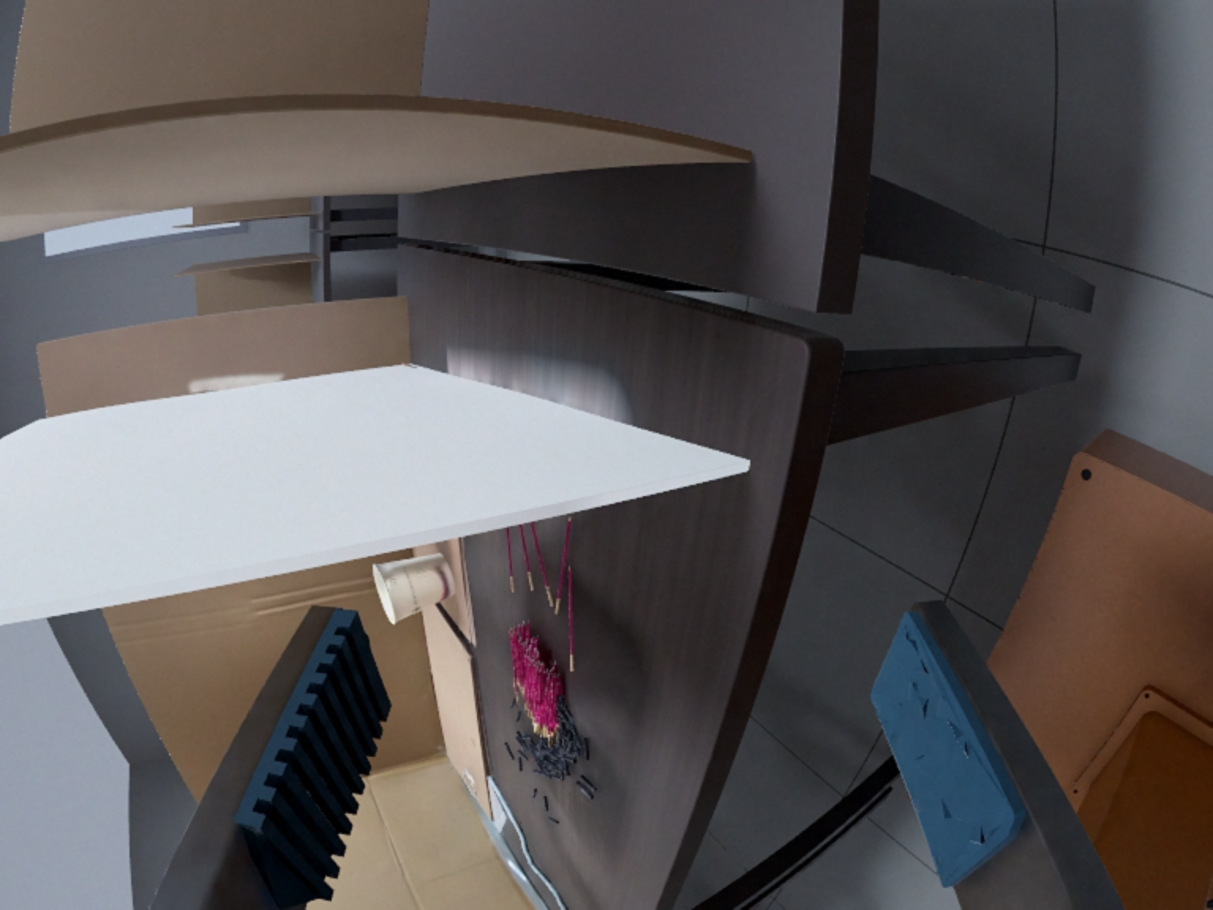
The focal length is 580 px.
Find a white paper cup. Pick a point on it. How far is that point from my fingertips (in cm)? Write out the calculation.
Where the fingertips would meet: at (632, 673), depth ≈ 8.9 cm
White paper cup: at (406, 588), depth ≈ 62.2 cm
Forward = object depth - fingertip depth = 62.2 - 8.9 = 53.3 cm
Right of the fingertips ≈ -23.4 cm
Down from the fingertips ≈ 11.8 cm
Total distance = sqrt(forward^2 + right^2 + down^2) = sqrt(53.3^2 + (-23.4)^2 + 11.8^2) = 59.4 cm
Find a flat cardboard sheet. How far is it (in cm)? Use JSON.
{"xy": [450, 673], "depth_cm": 75.4}
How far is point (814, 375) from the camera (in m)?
0.21
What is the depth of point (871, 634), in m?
1.02
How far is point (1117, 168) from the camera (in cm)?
49.8
